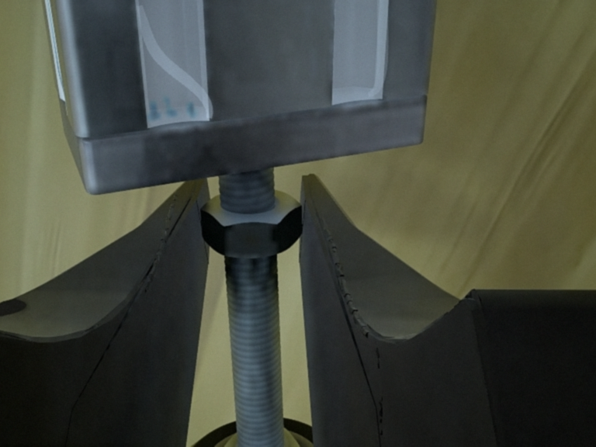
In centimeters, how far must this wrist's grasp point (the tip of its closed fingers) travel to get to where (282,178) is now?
14.0

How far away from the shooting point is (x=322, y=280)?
0.10 m

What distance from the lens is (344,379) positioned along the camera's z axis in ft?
0.27

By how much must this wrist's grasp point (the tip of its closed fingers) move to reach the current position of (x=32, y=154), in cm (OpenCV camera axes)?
(-9.9, -1.7, 14.5)

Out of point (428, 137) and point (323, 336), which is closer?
point (323, 336)

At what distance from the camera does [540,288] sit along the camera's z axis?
0.30 metres

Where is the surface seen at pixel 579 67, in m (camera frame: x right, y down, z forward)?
(0.099, -0.055, 0.243)

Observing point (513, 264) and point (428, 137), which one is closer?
point (428, 137)

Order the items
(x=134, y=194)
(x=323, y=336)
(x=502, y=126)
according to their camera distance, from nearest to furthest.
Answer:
(x=323, y=336) < (x=502, y=126) < (x=134, y=194)

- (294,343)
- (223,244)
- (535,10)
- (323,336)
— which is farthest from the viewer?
(294,343)

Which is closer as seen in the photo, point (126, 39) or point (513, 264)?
point (126, 39)

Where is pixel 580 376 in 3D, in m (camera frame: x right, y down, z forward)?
(0.013, 0.007, 0.032)

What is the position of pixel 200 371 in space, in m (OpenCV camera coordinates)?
(-0.049, 0.075, 0.354)

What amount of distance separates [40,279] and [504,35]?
230 mm

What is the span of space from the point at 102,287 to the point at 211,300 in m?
0.24

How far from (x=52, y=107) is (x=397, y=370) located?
252 millimetres

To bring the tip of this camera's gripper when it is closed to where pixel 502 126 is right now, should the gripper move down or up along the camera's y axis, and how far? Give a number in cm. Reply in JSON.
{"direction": "up", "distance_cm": 2.5}

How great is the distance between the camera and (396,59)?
11.5 centimetres

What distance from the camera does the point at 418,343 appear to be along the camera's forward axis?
1.76 inches

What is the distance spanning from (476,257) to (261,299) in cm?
18.0

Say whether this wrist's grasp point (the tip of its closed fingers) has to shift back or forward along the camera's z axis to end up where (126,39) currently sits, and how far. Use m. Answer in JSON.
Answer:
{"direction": "back", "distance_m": 0.046}

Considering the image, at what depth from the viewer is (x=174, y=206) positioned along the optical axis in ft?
0.39

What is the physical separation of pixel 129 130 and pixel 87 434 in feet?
0.16

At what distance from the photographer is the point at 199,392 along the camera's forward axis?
364 mm

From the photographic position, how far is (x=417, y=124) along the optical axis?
122 millimetres

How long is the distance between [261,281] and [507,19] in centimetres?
15.2

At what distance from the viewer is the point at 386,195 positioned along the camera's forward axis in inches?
11.09
